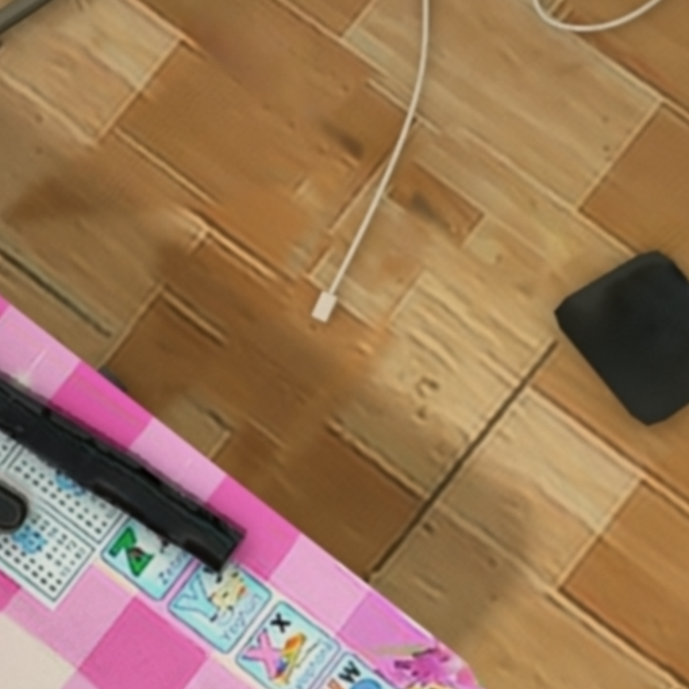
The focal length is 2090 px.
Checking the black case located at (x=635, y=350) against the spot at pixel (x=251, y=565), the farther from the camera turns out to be the black case located at (x=635, y=350).
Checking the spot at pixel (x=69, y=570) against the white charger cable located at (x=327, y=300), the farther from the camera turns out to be the white charger cable located at (x=327, y=300).
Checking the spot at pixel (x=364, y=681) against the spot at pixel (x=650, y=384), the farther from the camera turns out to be the spot at pixel (x=650, y=384).
